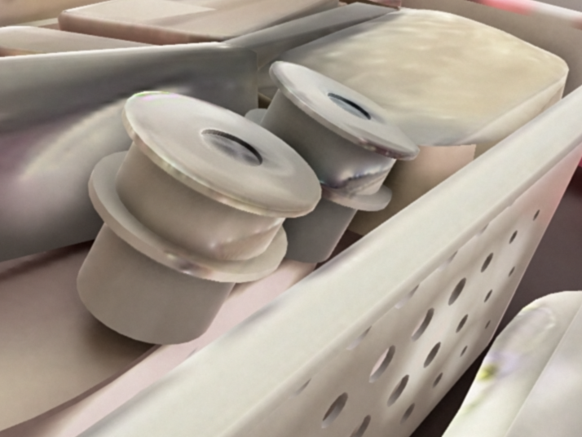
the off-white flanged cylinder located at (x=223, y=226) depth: 0.12 m
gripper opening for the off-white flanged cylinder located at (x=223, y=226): 0.04 m
